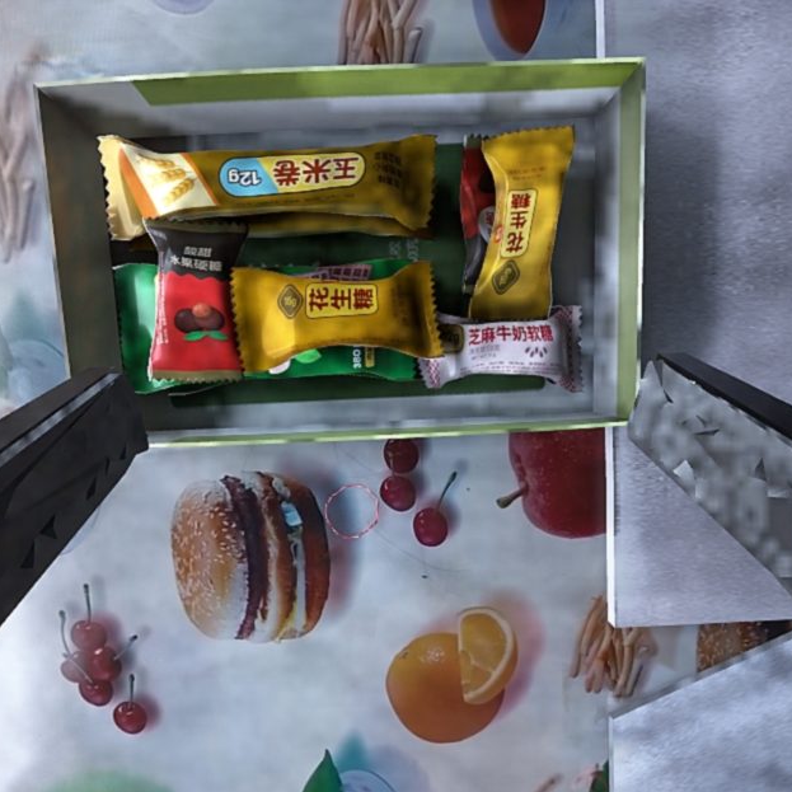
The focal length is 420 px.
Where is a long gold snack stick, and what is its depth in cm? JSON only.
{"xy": [232, 176], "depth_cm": 16.7}
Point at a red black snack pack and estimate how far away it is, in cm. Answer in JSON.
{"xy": [197, 351], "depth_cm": 17.7}
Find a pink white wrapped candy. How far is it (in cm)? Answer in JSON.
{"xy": [467, 354], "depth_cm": 18.2}
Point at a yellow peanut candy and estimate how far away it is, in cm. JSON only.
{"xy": [519, 279], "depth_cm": 19.1}
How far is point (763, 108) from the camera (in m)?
0.204
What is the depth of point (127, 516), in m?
0.227
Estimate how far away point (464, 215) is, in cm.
20.4
